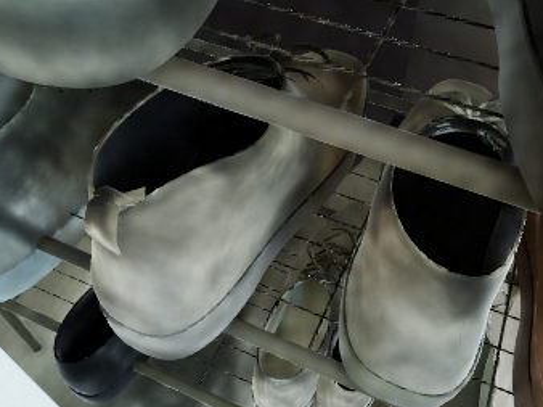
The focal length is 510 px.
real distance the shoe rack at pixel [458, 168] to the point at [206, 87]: 9.1 centimetres
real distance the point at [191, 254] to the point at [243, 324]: 9.1 centimetres
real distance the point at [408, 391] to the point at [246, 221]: 13.2 centimetres
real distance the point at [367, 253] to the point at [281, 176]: 6.5 centimetres
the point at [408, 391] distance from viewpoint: 28.5 centimetres
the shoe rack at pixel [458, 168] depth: 16.3 centimetres
